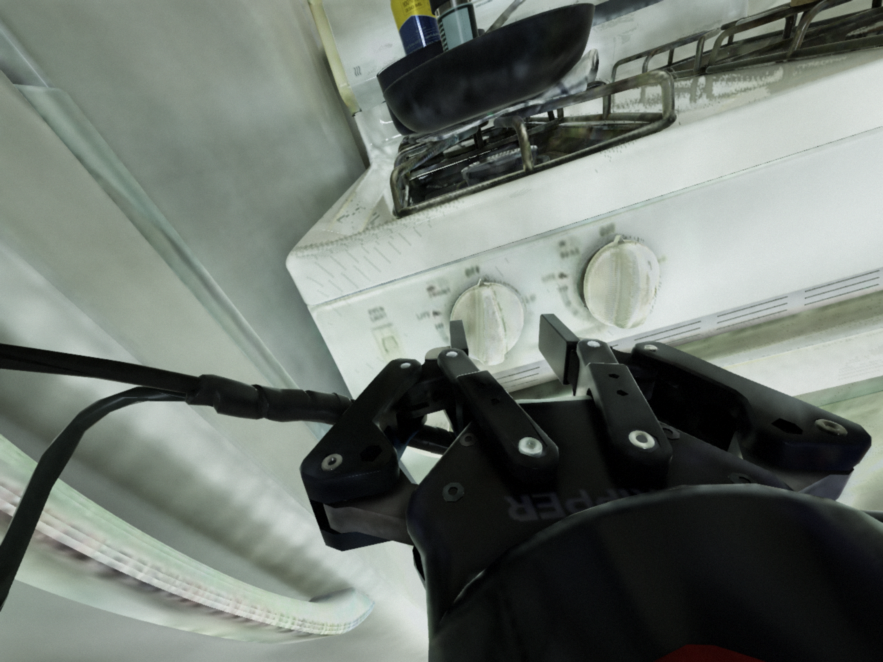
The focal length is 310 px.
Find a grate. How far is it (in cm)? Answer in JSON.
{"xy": [427, 153], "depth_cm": 24.6}
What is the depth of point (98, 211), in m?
0.129
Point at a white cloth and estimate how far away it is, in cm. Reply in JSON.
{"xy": [563, 85], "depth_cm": 26.4}
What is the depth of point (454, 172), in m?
0.411
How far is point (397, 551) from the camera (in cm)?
31.5
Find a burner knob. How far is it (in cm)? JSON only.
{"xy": [488, 312], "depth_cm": 18.3}
